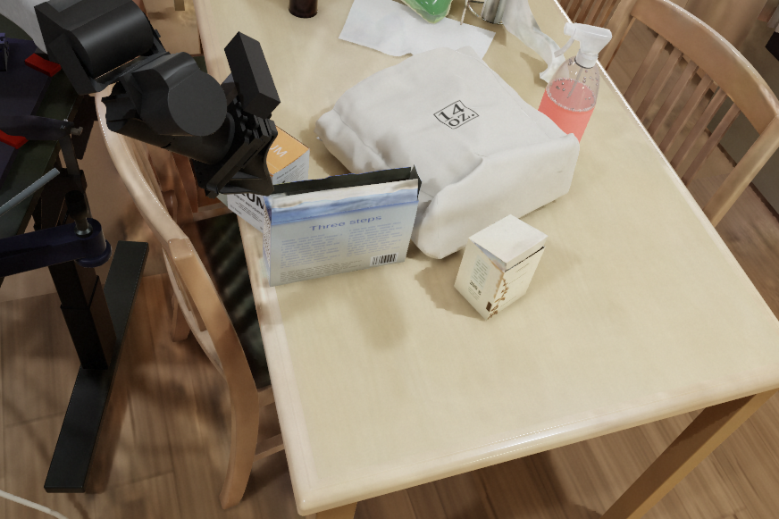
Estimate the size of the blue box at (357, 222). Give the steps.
Real size ~ 19.9 cm
Opposite edges: (263, 237), (416, 214)
Apparent size = sqrt((416 - 263)**2 + (237 - 214)**2) = 155 px
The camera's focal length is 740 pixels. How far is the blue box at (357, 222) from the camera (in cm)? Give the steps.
Distance from the camera = focal length * real size / apparent size = 740 * 19.9 / 155 = 95.0 cm
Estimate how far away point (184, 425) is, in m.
1.608
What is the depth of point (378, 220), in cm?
96.5
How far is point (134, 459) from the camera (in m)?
1.541
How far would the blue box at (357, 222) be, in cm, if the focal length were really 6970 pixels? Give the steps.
Distance from the camera = focal length * real size / apparent size = 6970 * 19.9 / 155 = 894.9 cm
